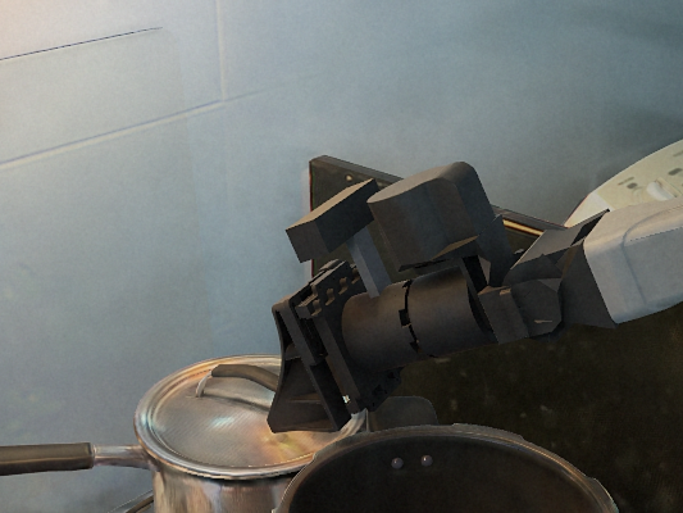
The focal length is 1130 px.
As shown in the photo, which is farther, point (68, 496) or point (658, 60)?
point (658, 60)

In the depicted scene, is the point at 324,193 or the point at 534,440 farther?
the point at 324,193

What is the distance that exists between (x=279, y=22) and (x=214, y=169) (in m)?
0.158

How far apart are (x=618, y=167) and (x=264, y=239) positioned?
0.684m

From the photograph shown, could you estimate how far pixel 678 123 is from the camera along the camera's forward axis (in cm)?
173.8

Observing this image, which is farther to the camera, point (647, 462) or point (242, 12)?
point (242, 12)

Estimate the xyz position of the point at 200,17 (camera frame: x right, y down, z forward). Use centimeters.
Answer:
(-12.9, -21.9, 103.4)

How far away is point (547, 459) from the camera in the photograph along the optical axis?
791mm

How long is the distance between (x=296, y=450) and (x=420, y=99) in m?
0.557

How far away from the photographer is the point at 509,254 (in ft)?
2.488

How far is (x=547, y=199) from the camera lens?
1535 millimetres

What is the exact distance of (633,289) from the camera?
673 mm

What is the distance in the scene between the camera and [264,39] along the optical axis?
1.096 meters

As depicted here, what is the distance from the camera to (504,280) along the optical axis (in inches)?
27.84

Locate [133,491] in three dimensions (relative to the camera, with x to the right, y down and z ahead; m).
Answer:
(-0.210, 0.238, 1.140)

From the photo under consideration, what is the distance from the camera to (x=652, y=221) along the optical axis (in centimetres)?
66.4

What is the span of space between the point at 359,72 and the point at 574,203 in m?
0.507

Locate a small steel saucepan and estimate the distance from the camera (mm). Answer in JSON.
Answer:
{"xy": [260, 496], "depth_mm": 838}
